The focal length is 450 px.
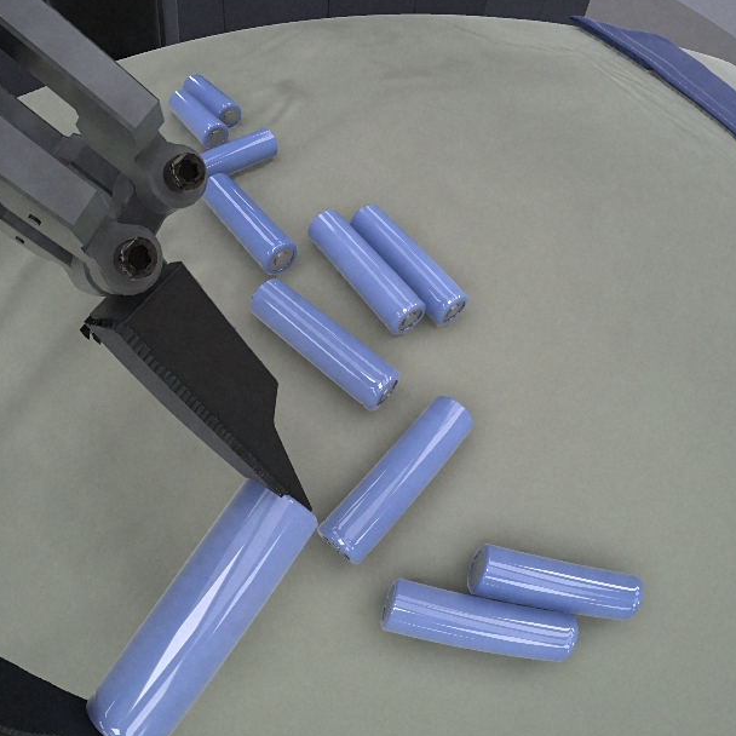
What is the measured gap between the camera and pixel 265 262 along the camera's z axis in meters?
0.184

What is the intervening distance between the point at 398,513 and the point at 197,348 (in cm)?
9.9

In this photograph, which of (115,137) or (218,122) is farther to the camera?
(218,122)

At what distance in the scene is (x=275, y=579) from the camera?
79 mm

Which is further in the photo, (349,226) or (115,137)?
(349,226)

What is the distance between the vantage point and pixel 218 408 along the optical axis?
6.5cm

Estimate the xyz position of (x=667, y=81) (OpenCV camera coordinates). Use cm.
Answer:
(41.4, -38.5, 42.8)

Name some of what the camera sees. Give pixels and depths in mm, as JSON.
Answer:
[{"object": "blue battery", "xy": [257, 539], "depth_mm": 78}]

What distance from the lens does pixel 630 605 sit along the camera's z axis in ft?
0.409

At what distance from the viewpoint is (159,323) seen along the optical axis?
5.6cm

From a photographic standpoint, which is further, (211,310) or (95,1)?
(95,1)

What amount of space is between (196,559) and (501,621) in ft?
0.317

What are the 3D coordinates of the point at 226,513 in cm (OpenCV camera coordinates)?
(-2.7, 2.9, 8.2)

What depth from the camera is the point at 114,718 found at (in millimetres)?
57

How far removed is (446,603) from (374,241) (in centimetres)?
14.8

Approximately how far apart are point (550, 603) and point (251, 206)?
20.2cm

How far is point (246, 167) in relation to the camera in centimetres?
22.8

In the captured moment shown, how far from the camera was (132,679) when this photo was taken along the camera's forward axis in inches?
2.42
